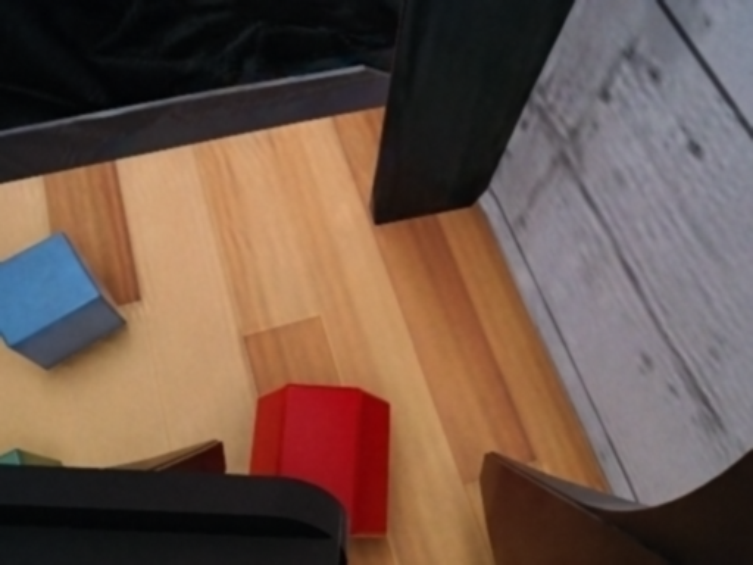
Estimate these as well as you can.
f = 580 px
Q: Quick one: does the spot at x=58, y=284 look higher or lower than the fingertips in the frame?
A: higher
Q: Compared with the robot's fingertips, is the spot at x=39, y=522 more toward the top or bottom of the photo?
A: bottom
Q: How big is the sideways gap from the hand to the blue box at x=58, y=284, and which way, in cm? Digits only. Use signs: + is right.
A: -9.5
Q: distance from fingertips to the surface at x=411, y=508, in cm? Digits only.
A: 4.8
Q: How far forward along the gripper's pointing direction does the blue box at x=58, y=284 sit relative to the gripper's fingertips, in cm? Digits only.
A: 4.7
